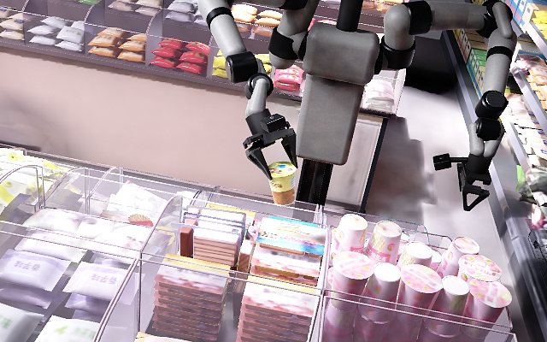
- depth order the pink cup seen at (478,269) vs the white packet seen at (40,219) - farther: the white packet
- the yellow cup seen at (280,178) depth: 1.3m
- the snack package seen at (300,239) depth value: 1.1m
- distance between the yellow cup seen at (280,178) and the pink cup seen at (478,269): 0.5m
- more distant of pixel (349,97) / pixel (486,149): pixel (349,97)
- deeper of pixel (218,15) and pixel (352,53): pixel (352,53)
